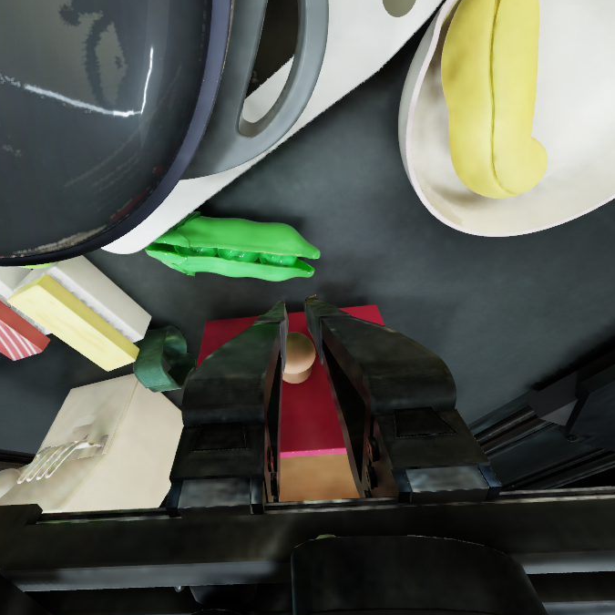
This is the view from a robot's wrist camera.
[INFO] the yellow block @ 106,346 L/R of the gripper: left
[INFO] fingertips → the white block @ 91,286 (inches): 5
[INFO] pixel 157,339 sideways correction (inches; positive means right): -4
